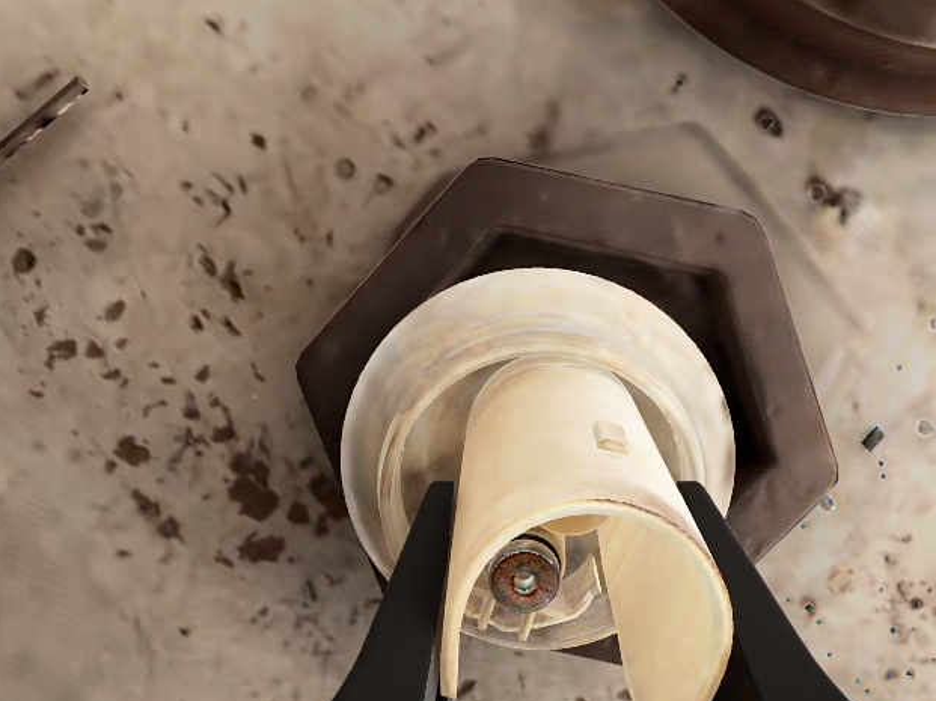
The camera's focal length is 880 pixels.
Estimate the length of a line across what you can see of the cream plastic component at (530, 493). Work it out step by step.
Real size ~ 7.1 cm
Edges: (343, 492), (730, 496)
Size in pixels = sqrt((730 - 343)**2 + (496 - 492)**2) = 387 px
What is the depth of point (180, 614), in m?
0.233
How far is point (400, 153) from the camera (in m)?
0.212
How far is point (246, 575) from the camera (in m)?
0.231
